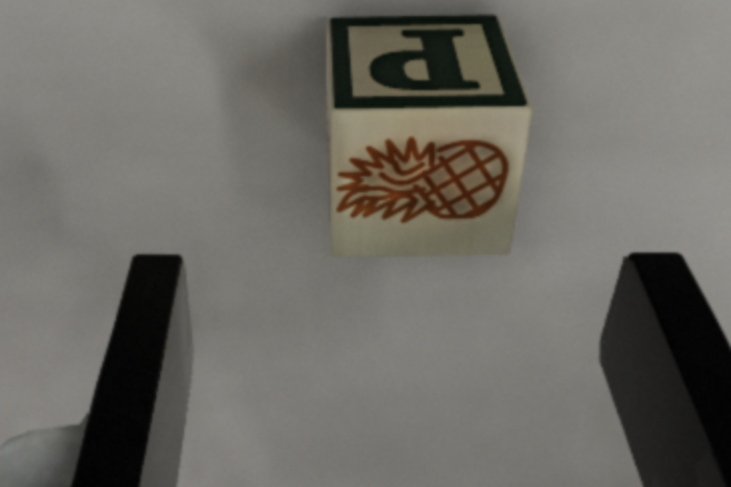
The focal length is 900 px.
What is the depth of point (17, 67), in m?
0.161
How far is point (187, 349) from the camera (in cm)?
12.3
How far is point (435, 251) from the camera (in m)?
0.146
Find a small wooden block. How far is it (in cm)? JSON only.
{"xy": [397, 85], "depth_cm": 13.5}
